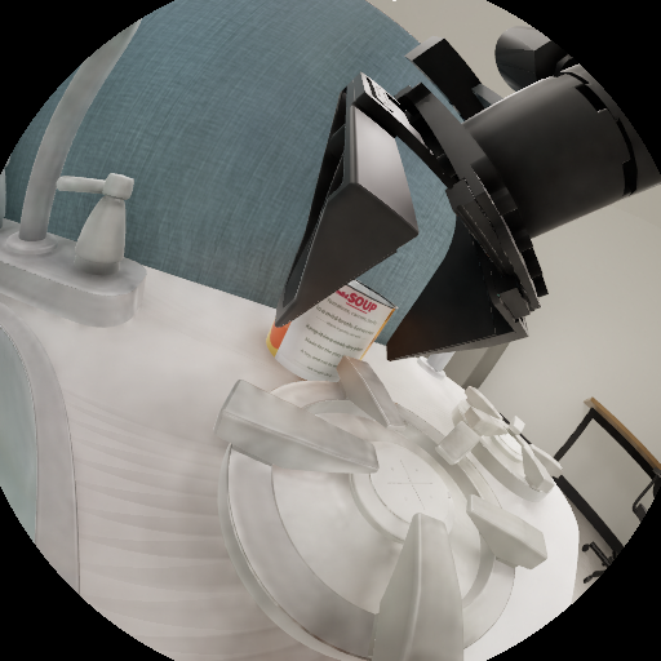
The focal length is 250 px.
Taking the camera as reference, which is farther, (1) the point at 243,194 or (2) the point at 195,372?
(1) the point at 243,194

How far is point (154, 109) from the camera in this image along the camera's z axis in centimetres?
9.2

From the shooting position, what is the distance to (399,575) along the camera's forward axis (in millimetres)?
37

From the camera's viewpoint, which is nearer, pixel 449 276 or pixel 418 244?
pixel 449 276

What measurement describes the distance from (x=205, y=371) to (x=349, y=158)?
3.68 inches

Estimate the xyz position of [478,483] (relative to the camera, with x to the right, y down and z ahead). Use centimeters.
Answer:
(7.6, 7.9, 9.7)

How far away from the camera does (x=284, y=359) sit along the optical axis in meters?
0.133

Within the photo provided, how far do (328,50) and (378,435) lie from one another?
10.65 inches

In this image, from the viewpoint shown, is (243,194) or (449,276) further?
(243,194)

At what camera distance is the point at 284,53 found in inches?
3.99

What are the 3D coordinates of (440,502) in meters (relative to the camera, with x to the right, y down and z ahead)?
(0.041, 0.064, 0.071)

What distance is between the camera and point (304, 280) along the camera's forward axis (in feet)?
0.244

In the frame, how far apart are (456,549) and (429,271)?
25.6 centimetres

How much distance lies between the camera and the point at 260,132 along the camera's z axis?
13.4 centimetres

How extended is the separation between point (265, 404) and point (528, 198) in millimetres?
104

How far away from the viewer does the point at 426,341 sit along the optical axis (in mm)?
135

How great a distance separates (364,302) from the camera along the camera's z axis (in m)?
0.119
